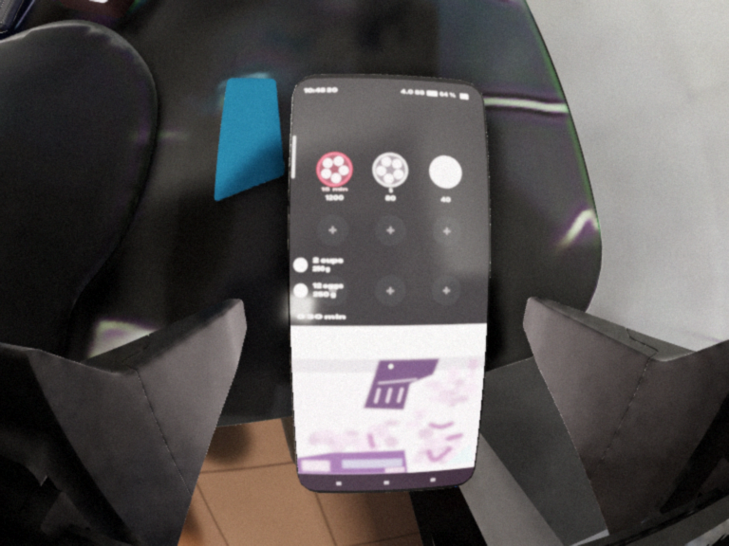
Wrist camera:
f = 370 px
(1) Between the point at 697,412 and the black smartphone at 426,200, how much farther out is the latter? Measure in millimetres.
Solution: 84 mm
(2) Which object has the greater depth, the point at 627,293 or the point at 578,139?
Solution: the point at 627,293
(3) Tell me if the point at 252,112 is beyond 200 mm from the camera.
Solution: nope
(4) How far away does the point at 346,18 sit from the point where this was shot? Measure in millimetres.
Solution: 132 mm
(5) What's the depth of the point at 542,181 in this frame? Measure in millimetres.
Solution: 138 mm
